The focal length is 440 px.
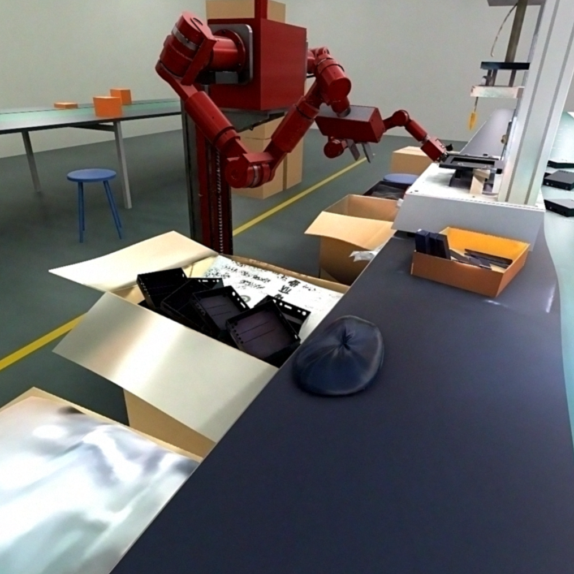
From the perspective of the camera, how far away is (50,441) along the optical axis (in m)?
0.663

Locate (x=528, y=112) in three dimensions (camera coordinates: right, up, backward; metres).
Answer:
(0.521, 0.377, -0.941)

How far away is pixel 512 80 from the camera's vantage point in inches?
40.48

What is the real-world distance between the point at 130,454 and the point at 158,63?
0.865 m

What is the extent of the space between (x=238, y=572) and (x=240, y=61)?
3.785ft

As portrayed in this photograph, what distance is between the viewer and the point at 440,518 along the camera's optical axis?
16.76 inches

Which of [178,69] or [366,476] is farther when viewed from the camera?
[178,69]

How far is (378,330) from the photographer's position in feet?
2.304

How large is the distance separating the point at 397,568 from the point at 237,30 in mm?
1210

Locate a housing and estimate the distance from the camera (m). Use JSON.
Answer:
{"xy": [272, 334], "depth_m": 0.863}

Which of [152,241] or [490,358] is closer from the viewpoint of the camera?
[490,358]

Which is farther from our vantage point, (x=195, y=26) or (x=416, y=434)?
(x=195, y=26)

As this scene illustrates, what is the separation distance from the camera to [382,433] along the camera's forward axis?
0.524 metres

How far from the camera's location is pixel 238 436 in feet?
1.684

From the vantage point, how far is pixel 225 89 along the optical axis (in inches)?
49.67

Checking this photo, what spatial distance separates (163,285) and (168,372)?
265mm

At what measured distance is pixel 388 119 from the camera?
167.0 cm

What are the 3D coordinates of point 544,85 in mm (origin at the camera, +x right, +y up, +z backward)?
(533, 417, -904)
